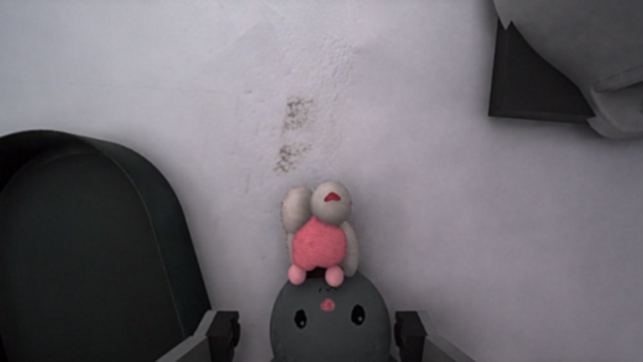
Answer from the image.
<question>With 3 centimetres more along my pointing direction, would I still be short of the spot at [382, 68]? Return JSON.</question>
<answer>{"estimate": true}</answer>
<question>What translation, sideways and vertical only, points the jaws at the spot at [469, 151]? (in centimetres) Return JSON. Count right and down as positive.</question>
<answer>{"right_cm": 9.1, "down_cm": -7.8}</answer>
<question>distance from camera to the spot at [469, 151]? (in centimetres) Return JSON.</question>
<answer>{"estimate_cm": 16.3}</answer>
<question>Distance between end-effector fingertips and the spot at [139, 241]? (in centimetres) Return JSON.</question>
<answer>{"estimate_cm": 12.8}</answer>
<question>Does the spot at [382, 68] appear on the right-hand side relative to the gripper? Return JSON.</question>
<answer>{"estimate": true}</answer>
